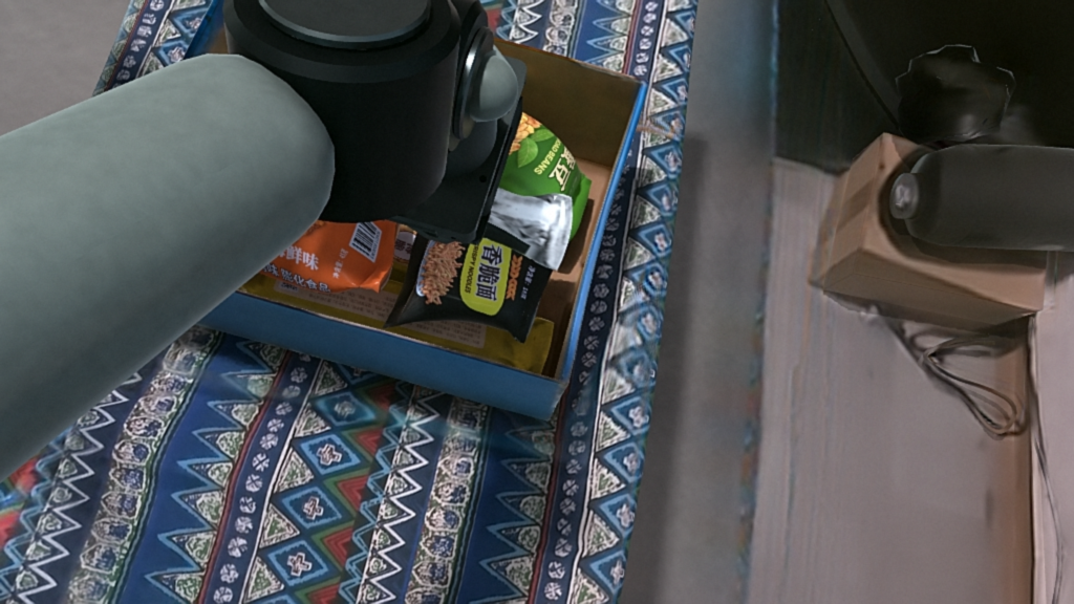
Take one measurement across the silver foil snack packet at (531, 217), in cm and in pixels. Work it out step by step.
Physical size: about 3.9 cm
Opposite edges: (520, 253), (539, 195)
Size in the image = sqrt((539 - 520)^2 + (253 - 195)^2) = 61 px
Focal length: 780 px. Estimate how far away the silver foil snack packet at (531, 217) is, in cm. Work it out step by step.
Distance from the camera = focal length * physical size / size in the image = 780 * 3.9 / 61 = 49.9 cm
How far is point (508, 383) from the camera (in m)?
0.507
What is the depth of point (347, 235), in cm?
52.5
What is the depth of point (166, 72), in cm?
18.6
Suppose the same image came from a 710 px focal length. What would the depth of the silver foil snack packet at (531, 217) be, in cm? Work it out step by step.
Distance from the camera = focal length * physical size / size in the image = 710 * 3.9 / 61 = 45.4 cm
